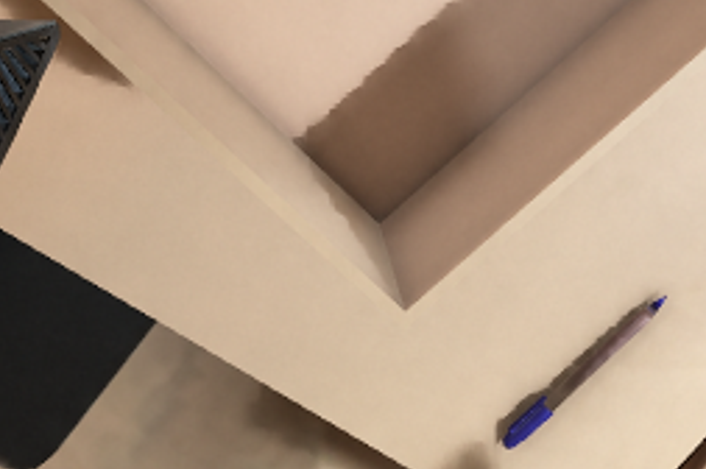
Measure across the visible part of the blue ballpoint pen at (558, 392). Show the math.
Physical size ~ 12.4 cm
Edges: (504, 446), (654, 301)
Size in pixels = sqrt((654 - 504)**2 + (446 - 301)**2) = 209 px
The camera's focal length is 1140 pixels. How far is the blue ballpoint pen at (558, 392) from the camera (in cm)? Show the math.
Depth = focal length * physical size / size in pixels = 1140 * 12.4 / 209 = 67.6 cm
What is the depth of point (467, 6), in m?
0.484
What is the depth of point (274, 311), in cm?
63.3
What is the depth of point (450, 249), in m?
0.448
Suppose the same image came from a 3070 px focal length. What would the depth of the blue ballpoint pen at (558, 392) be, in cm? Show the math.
Depth = focal length * physical size / size in pixels = 3070 * 12.4 / 209 = 182.1 cm
